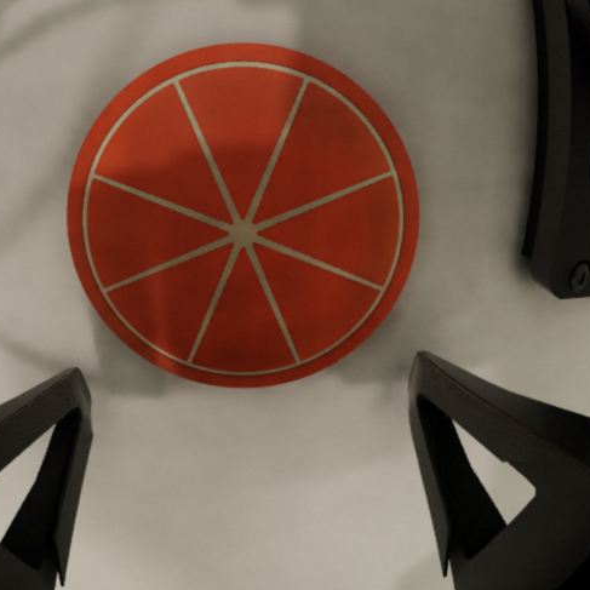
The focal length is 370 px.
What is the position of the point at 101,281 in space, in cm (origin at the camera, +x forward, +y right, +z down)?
(9.5, -5.4, -0.3)

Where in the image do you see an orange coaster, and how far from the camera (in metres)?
(241,251), 0.097 metres

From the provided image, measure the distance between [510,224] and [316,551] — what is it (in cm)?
18.0

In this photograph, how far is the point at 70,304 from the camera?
10.0 centimetres

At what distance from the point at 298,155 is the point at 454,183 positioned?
0.159 feet

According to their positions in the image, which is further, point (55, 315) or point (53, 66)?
point (55, 315)

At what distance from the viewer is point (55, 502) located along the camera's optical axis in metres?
0.07

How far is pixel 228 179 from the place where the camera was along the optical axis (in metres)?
0.09

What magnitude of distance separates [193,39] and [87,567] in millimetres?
282

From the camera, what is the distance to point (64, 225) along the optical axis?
3.56 inches

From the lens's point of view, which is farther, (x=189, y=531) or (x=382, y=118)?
(x=189, y=531)

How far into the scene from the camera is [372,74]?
3.38 inches

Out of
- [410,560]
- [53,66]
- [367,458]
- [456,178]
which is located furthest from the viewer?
[410,560]

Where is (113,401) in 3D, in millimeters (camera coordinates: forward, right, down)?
(116, -61, 39)

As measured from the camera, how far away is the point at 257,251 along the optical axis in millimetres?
98

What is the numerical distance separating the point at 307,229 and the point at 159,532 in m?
0.16

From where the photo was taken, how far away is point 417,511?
0.17m

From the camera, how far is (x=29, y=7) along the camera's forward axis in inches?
2.46
